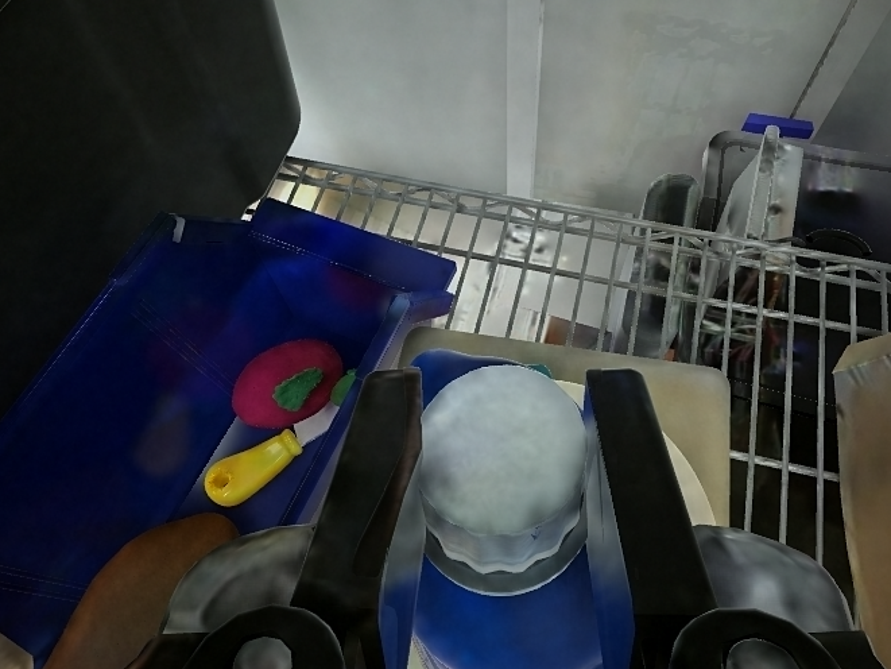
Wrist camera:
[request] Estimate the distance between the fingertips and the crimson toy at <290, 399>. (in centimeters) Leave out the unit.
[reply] 28.4
